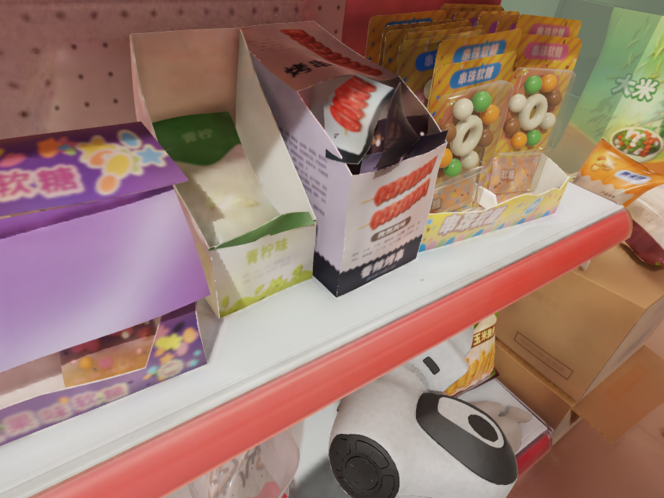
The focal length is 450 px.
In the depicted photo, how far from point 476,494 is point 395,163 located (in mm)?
307

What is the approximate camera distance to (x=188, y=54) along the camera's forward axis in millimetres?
362

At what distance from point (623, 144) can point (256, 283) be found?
151.1 cm

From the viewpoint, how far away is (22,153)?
24.6 centimetres

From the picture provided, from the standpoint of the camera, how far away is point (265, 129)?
377mm

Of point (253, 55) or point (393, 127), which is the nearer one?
point (393, 127)

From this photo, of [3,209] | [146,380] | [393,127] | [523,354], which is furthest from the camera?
[523,354]

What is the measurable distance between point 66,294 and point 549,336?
69.8 cm

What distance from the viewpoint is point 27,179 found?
234 mm

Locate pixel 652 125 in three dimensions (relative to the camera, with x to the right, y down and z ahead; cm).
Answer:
(97.2, -37.5, 140.2)

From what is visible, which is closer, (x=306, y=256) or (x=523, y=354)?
(x=306, y=256)

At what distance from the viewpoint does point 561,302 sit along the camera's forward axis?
0.69 metres

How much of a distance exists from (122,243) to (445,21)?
360 millimetres

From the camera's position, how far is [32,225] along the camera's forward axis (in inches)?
9.67

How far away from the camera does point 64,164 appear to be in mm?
247

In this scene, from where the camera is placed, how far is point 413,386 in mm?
494

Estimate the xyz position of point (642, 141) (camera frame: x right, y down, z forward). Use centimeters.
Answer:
(96.3, -33.4, 142.9)
